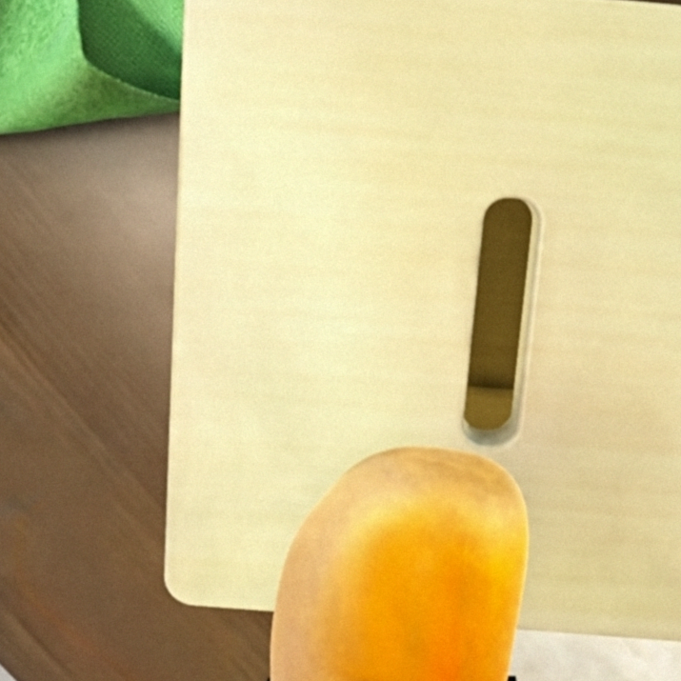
the point at (469, 661) depth (from camera) (millimeters):
75
viewer distance to the bread loaf @ (421, 545) (millimeters):
73
the wooden box @ (410, 279) camera distance (millimeters):
130
the point at (72, 398) z-depth (millimeters):
277
the point at (211, 95) distance from lens (millimeters):
125
farther from camera (the point at (218, 39) vs the point at (63, 20)):
point at (63, 20)
